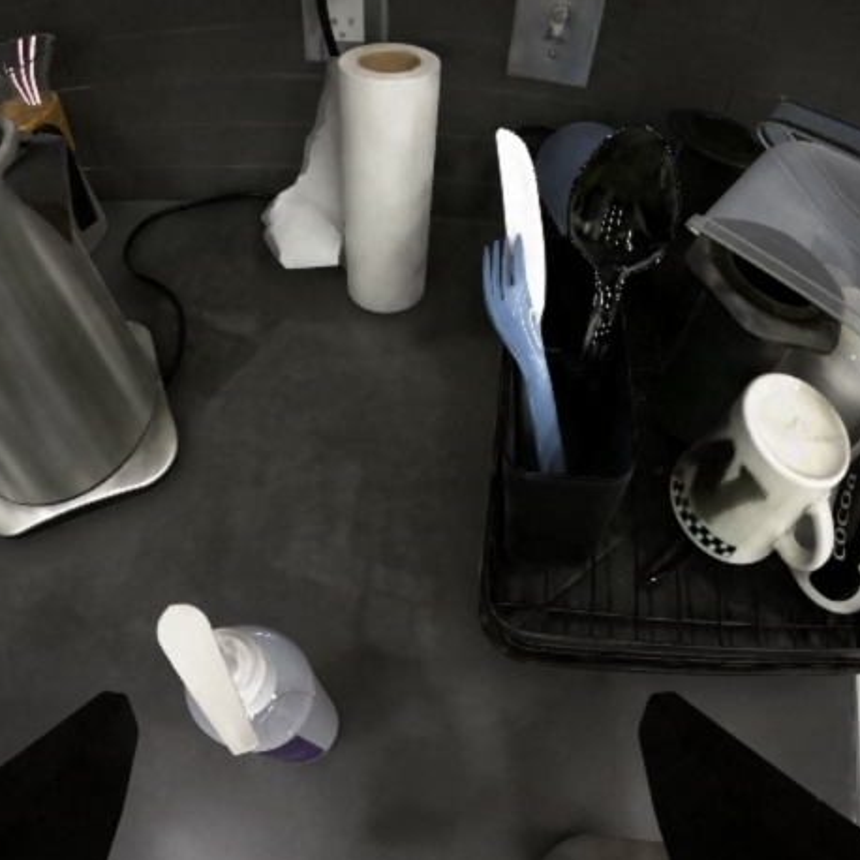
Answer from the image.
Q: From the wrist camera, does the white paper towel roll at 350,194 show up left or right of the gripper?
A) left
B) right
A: A)
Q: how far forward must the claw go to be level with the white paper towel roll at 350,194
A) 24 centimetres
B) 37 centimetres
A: B)
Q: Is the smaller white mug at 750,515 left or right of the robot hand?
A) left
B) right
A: B)
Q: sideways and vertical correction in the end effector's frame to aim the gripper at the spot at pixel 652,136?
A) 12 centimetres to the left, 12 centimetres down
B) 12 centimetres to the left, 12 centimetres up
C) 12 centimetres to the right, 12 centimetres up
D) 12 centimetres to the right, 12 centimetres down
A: C)
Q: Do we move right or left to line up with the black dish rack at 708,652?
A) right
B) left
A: A)
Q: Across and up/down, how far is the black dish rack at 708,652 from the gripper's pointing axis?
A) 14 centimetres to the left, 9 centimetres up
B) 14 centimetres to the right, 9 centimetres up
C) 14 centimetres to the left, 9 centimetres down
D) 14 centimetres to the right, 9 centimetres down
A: D)
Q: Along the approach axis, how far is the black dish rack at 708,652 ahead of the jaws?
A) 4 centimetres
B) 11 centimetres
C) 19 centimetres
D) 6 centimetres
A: B)
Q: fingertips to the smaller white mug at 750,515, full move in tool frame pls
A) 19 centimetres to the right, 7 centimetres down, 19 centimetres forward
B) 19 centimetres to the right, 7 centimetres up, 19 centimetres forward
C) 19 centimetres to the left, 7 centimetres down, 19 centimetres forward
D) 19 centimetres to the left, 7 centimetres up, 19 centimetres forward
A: A)
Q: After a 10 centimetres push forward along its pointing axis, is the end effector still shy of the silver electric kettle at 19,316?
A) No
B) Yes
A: B)
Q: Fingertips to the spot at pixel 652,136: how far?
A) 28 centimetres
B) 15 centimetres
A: A)
